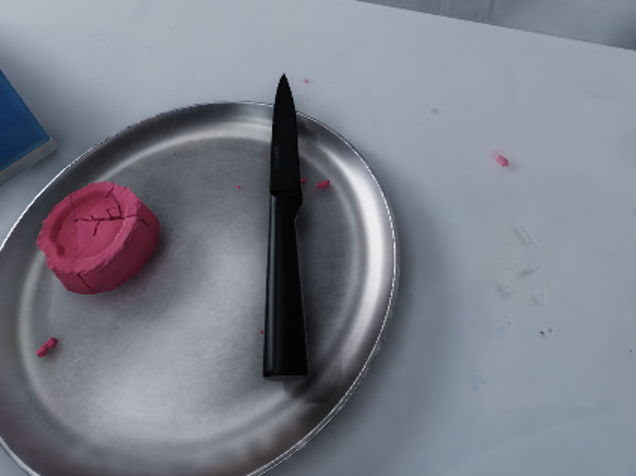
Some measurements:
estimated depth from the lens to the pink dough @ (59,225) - 25.4 centimetres.
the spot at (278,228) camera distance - 24.6 centimetres.
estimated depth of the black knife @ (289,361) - 21.0 centimetres.
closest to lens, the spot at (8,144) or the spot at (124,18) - The spot at (8,144).
